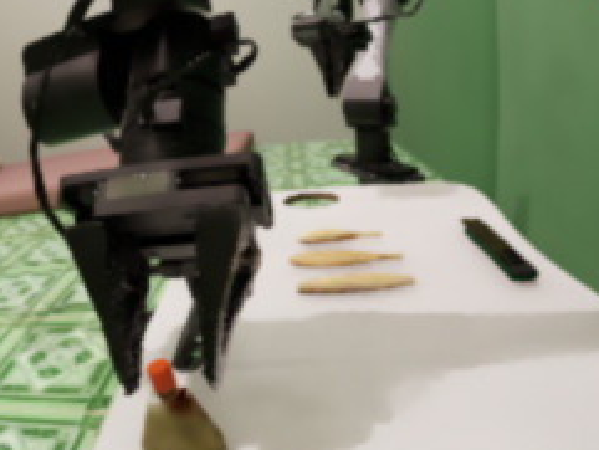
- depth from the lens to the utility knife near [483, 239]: 44 cm.
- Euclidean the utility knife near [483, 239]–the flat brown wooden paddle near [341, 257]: 14 cm.
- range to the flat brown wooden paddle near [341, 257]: 43 cm.
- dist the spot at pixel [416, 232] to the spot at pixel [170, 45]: 35 cm.
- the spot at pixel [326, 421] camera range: 24 cm.
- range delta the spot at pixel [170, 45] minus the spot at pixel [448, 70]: -135 cm.
